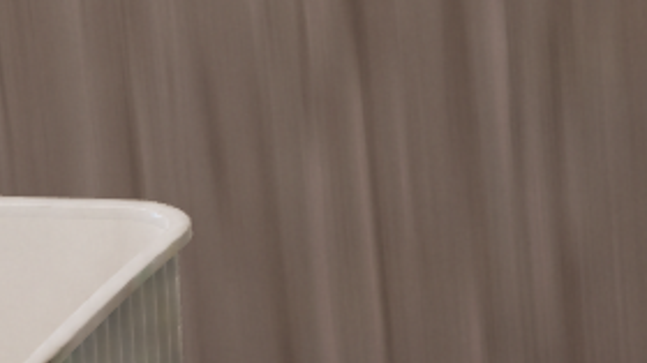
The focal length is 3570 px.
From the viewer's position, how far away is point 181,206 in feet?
4.55

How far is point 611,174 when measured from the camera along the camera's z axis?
1280 millimetres

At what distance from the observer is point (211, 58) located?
135.6 cm

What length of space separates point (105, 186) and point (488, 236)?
0.563ft

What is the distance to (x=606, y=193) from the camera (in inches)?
50.55

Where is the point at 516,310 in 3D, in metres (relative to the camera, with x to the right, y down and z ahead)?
(0.071, 0.048, 1.321)

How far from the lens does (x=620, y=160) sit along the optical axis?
1.28m

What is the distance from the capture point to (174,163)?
1382mm

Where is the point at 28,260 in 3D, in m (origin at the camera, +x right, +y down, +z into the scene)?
(-0.086, 0.023, 1.048)

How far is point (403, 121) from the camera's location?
1320mm

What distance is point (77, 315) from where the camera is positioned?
0.94 metres

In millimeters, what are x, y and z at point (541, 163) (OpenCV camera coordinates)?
(79, -7, 1294)

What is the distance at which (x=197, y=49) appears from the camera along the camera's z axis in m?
1.36
